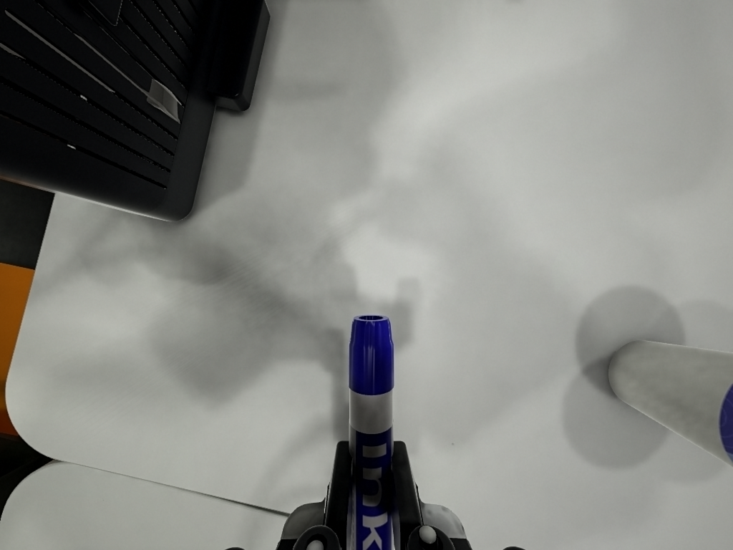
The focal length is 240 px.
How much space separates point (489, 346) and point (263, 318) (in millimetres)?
169

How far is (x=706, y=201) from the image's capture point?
0.18 meters

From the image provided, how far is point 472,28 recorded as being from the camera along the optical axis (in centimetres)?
17.9

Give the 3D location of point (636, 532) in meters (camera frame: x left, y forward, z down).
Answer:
(-0.204, 0.182, 0.195)

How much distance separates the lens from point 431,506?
0.07 meters

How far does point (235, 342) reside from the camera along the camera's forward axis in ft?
0.57

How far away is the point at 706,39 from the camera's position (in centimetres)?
18.3

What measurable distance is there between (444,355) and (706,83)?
28.7 centimetres

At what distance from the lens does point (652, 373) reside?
153 mm

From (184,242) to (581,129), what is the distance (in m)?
0.31

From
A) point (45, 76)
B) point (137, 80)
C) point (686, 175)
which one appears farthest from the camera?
point (686, 175)

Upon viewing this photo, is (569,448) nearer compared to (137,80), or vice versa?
(137,80)

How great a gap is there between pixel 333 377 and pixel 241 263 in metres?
0.11

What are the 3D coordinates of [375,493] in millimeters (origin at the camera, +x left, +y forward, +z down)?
(-3, 88, 80)

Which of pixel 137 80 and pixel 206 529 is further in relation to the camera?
pixel 206 529

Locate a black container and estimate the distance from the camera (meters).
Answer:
[124,155], 0.119 meters

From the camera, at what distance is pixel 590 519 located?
7.14 inches

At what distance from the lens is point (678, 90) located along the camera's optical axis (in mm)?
182
